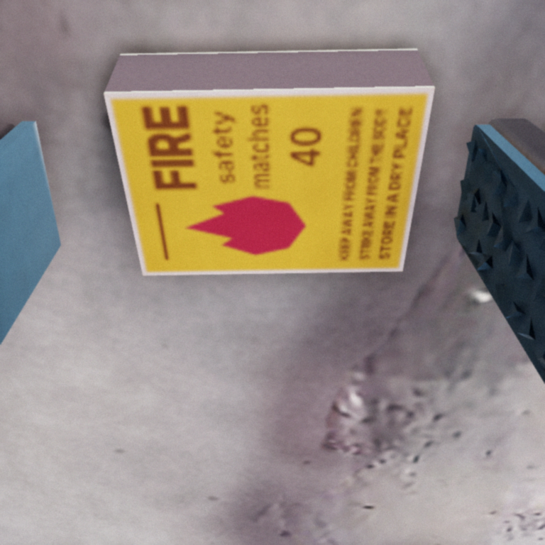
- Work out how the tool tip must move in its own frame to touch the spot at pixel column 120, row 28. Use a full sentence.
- Measured from the fingertips in the end effector's frame, the spot at pixel column 120, row 28 lies 2.1 cm left, 2.0 cm up and 1.8 cm forward.
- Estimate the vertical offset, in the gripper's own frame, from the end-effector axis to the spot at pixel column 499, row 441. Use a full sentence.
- The up/down move of the end effector in its own frame that lines it up with the spot at pixel column 499, row 441 is 10.0 cm down.
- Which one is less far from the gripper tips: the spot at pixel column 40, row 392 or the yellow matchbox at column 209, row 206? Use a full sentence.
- The fingertips lie closer to one of the spot at pixel column 40, row 392 and the yellow matchbox at column 209, row 206: the yellow matchbox at column 209, row 206.
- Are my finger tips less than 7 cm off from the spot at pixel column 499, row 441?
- nope
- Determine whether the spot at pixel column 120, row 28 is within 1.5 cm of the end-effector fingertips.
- nope
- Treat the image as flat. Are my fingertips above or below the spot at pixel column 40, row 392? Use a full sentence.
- The fingertips appear above the spot at pixel column 40, row 392 in the image.
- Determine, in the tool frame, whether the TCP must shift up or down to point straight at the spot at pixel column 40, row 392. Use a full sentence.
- For pointing at the spot at pixel column 40, row 392, the required vertical shift in the gripper's frame is down.
